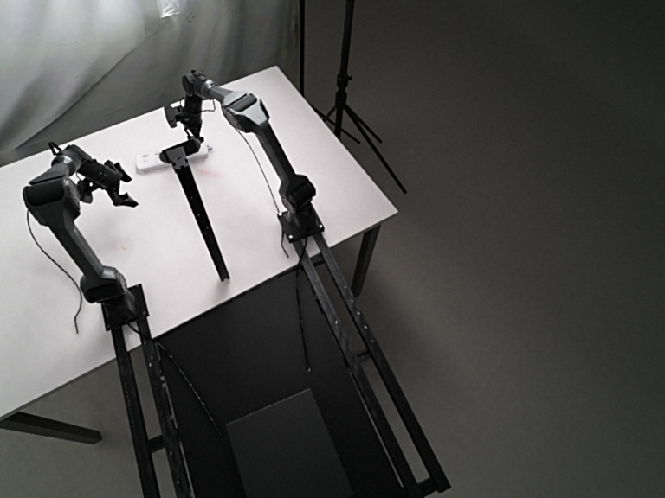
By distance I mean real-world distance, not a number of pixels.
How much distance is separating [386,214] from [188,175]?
0.76 metres

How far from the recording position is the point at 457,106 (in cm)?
278.9

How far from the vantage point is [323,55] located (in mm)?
2981

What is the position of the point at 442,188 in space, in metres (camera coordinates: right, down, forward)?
(0.630, -0.355, 2.449)

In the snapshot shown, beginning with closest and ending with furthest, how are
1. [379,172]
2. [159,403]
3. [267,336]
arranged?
[159,403]
[267,336]
[379,172]

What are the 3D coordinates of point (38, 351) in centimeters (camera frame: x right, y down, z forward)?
(-82.7, 28.8, 112.7)

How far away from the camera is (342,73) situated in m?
1.78

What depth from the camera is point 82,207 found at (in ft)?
4.48

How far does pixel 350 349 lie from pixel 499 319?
1.17m

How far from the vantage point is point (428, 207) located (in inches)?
93.57

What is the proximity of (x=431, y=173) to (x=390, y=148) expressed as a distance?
0.30 m

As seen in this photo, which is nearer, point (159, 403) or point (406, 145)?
point (159, 403)

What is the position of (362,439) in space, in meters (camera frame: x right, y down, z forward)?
(0.076, 0.494, 1.086)

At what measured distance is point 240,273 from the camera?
128.3cm

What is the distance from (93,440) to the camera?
1635mm

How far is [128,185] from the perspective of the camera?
1.42 m

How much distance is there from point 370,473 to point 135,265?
2.964ft

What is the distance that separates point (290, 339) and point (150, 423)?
38.31 inches

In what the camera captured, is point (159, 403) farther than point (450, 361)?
No

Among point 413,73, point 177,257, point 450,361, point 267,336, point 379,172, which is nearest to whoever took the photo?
point 267,336

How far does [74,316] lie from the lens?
1.18m

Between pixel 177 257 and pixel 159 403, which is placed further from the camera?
pixel 177 257

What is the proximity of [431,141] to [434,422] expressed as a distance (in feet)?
5.38
